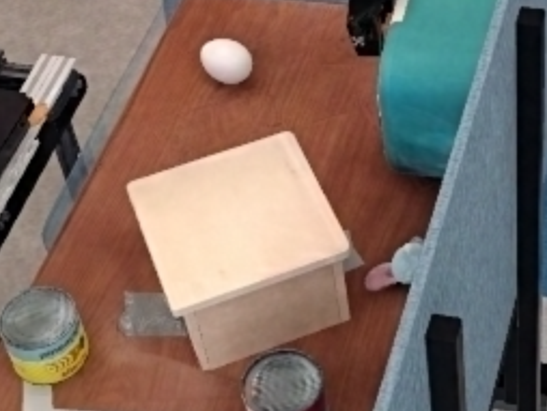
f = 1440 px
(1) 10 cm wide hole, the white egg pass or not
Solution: Yep.
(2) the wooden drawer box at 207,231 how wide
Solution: The width of the wooden drawer box at 207,231 is 15.0 cm.
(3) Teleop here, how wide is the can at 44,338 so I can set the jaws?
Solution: The can at 44,338 measures 6.1 cm across.
